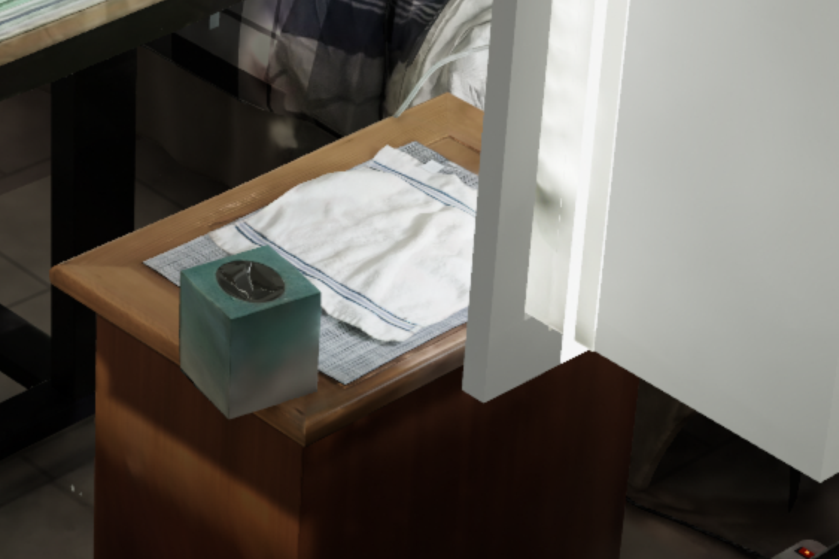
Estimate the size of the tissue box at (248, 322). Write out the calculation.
Actual size ≈ 16.6 cm
Endpoints: (228, 256), (273, 405)
Size in pixels = sqrt((273 - 228)^2 + (405 - 256)^2) = 156 px
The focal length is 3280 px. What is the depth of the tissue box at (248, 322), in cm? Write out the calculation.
Distance from the camera = focal length * actual size / size in pixels = 3280 * 16.6 / 156 = 349.0 cm
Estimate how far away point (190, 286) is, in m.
3.49
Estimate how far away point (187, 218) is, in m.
3.84
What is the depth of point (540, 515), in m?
3.96
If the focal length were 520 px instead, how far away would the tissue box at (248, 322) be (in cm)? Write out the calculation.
Distance from the camera = focal length * actual size / size in pixels = 520 * 16.6 / 156 = 55.3 cm
